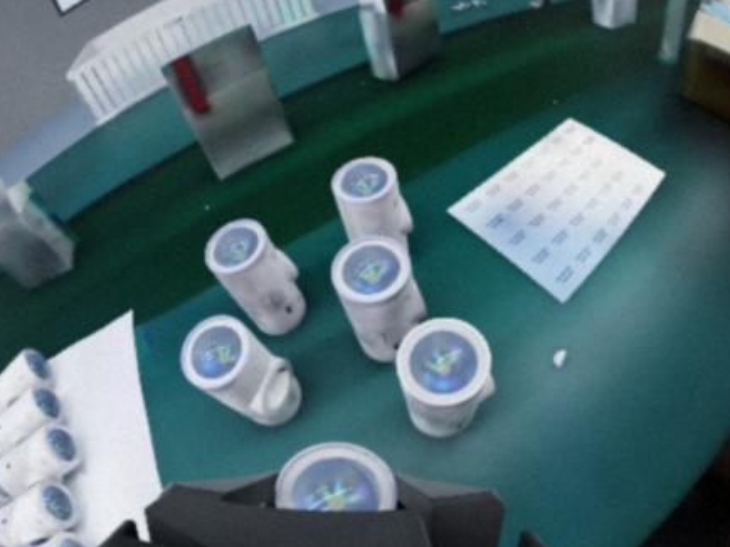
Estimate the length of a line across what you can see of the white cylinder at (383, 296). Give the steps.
Actual size: about 4.6 cm
Edge pixels: (346, 313), (415, 283)
Size in pixels = sqrt((415 - 346)^2 + (313 - 283)^2) = 75 px
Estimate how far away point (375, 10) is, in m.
0.47
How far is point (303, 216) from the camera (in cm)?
40.7
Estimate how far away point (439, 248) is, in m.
0.34
